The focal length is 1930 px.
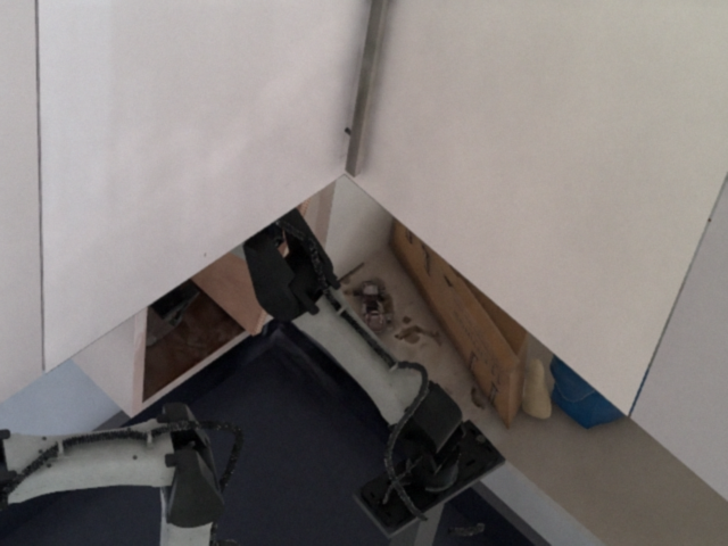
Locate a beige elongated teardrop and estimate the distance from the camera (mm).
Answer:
(537, 405), 2765 mm

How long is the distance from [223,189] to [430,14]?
297mm

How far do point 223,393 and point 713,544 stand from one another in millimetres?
1163

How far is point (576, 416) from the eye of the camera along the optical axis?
2.81 metres

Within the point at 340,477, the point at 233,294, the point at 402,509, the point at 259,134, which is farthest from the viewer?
the point at 340,477

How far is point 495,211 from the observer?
2111mm

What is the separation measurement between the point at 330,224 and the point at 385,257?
20.8 centimetres

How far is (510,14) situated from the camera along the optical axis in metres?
1.92

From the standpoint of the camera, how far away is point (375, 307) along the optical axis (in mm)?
2872

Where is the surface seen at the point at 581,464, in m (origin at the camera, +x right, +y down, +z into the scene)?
(0.311, 0.274, 2.764)

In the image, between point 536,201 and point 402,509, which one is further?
point 402,509

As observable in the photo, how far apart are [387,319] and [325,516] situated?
0.69m

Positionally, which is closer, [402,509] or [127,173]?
[127,173]

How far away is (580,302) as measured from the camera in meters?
2.08

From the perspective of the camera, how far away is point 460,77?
6.668ft

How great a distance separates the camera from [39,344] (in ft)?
6.63

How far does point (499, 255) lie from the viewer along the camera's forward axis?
7.051 ft

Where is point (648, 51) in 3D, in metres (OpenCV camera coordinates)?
(0.265, -0.206, 1.799)
